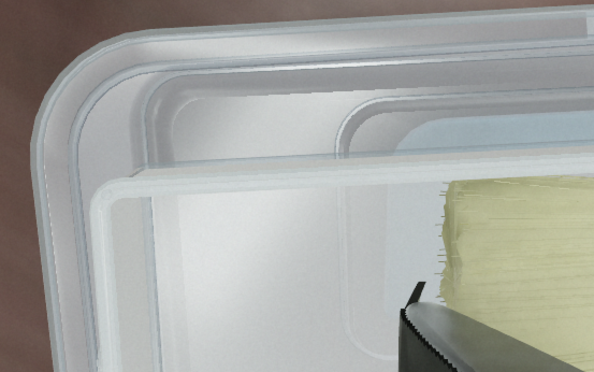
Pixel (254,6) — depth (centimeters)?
21 cm
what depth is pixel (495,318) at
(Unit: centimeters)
11 cm
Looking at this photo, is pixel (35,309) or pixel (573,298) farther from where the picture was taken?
pixel (35,309)
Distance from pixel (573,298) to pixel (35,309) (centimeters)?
15 cm
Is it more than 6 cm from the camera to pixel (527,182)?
yes
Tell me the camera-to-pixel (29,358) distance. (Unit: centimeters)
23 cm
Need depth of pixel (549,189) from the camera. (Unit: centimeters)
11 cm
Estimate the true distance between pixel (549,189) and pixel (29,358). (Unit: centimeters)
16 cm
